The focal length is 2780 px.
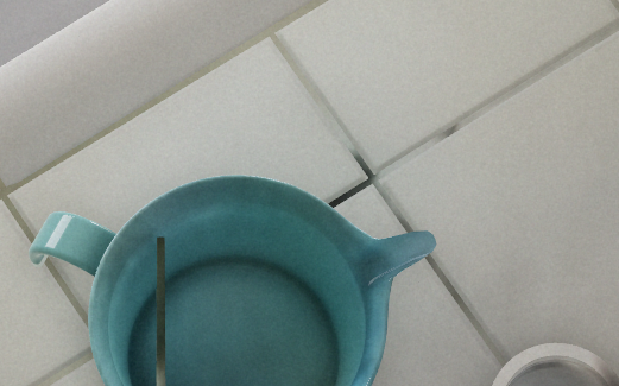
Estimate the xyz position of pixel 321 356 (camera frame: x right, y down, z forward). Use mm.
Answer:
(4, 56, 952)

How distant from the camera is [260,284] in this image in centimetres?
95.8

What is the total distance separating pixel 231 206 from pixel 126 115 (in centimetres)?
7.6

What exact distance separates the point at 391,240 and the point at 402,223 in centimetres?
6.6

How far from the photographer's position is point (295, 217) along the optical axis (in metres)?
0.916

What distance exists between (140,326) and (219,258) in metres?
0.036

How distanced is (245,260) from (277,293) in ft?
0.053

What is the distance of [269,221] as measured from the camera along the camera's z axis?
927 mm

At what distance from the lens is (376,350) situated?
894 mm

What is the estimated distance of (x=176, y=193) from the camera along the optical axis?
904 mm

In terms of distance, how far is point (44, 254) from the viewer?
0.912 meters

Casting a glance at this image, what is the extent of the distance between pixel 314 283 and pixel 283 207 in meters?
0.047

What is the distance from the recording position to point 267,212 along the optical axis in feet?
3.018

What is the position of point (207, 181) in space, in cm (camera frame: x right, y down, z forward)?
(-3.3, -0.4, 90.5)

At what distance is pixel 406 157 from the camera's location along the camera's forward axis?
3.205 ft

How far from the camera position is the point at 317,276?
0.944 metres

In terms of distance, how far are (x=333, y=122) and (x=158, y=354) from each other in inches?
5.10

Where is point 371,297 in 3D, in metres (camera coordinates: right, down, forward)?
(0.020, 0.034, 0.904)
